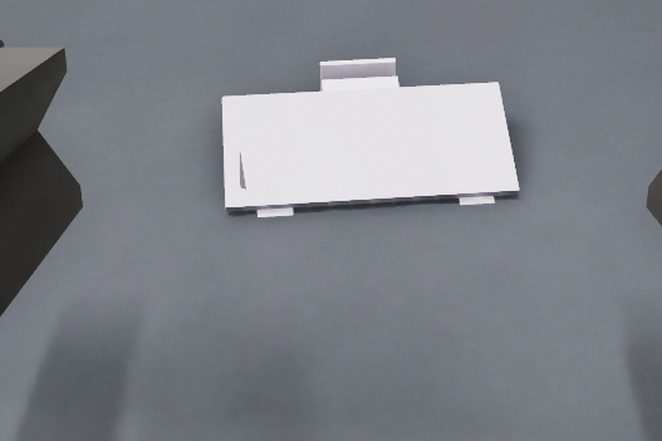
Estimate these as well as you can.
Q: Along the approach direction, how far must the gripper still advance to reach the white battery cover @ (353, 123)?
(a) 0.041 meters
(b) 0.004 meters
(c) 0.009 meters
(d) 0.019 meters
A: a
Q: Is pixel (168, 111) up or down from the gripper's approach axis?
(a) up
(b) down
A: b
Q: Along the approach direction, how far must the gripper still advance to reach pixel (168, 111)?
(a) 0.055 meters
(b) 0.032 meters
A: a
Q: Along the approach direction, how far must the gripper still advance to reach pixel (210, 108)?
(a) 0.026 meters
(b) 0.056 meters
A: b
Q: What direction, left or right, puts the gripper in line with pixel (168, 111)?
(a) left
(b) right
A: a
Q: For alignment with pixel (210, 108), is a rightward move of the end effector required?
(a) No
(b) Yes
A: a
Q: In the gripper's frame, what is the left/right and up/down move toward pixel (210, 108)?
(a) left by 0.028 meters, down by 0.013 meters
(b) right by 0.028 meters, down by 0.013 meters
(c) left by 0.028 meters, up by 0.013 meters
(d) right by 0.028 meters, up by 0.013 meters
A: a
